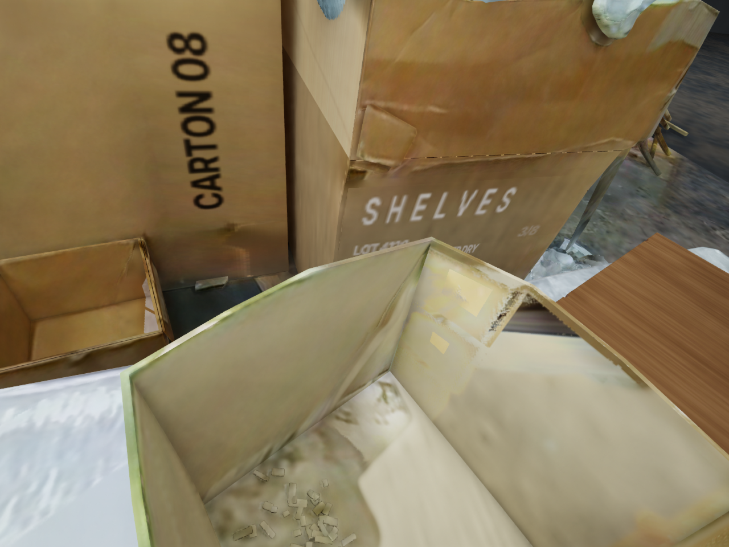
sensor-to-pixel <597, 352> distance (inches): 9
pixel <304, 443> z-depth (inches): 13
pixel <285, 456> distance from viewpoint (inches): 13
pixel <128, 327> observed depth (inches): 48
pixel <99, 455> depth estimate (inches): 12
